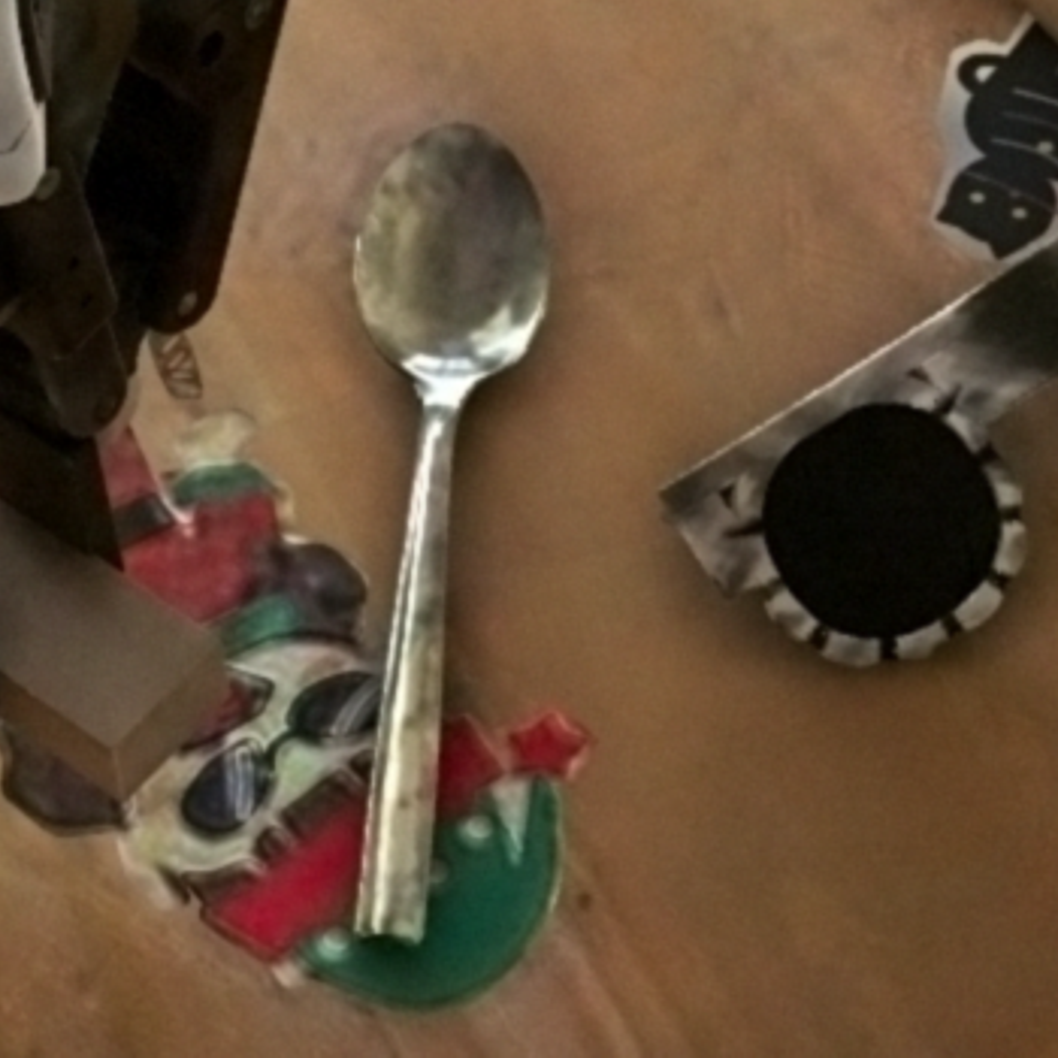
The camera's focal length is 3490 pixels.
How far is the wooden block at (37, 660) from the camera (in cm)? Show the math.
Actual size ≈ 2.8 cm
Endpoints: (1, 715), (103, 562)
Size in the image = √((103 − 1)² + (715 − 562)²) = 184 px
Depth = focal length × actual size ÷ size in the image = 3490 × 2.8 ÷ 184 = 53.1 cm
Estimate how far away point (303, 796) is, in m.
0.58
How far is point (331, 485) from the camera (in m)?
0.62
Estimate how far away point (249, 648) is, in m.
0.60
